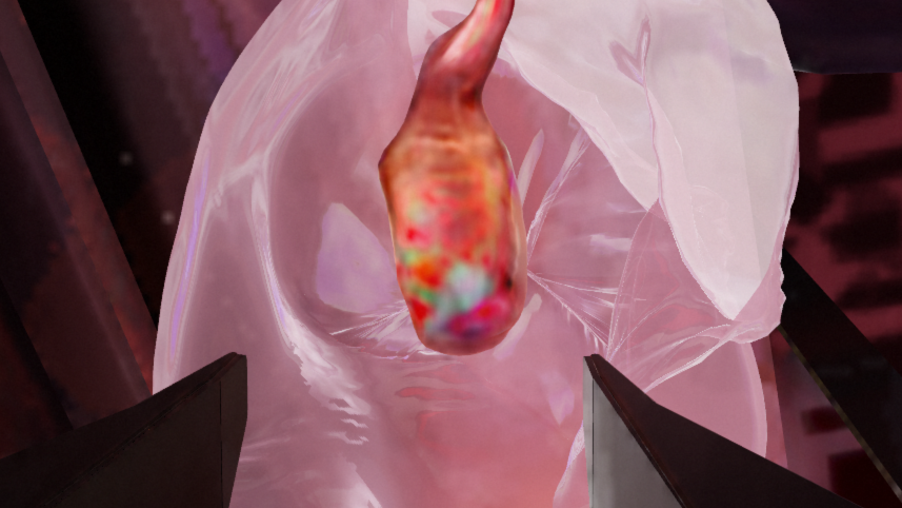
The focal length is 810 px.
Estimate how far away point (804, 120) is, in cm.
111.7
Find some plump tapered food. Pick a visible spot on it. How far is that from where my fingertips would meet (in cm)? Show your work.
Where the fingertips would meet: at (416, 431), depth ≈ 13.8 cm
Plump tapered food: at (468, 212), depth ≈ 27.5 cm
Ahead = object depth - fingertip depth = 27.5 - 13.8 = 13.7 cm
Right of the fingertips ≈ 0.7 cm
Down from the fingertips ≈ -3.9 cm
Distance = √(ahead² + right² + down²) = √(13.7² + 0.7² + (-3.9)²) = 14.3 cm
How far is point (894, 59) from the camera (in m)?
0.546
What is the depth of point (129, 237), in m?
0.329
